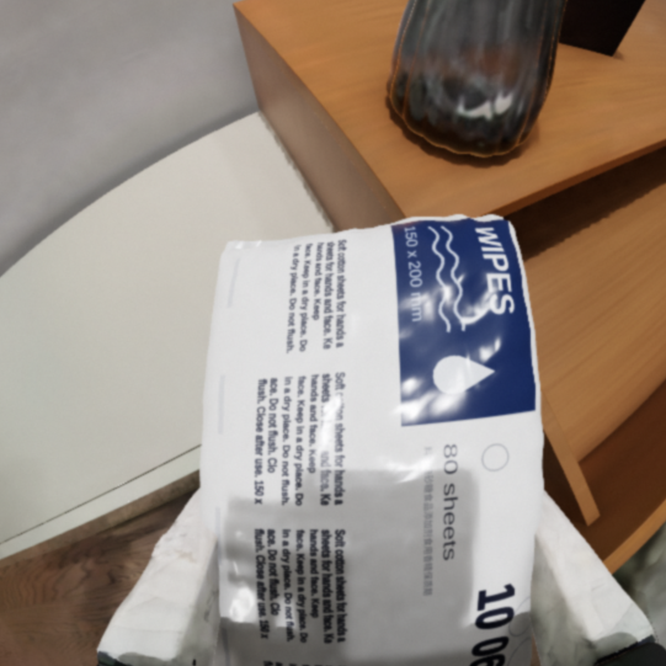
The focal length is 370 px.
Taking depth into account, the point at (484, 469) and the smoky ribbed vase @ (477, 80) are 16.4 centimeters apart.
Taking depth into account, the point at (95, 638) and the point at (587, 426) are 138.0 centimeters apart.
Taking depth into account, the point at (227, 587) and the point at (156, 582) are 2.1 centimeters apart.
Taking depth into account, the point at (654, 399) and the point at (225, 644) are 39.4 centimeters apart.
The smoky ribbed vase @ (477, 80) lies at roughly 13.6 centimeters from the camera.
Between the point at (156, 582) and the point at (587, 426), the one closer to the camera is the point at (156, 582).
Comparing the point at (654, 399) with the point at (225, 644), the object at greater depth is the point at (654, 399).
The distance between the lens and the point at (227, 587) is 8.0 centimeters.
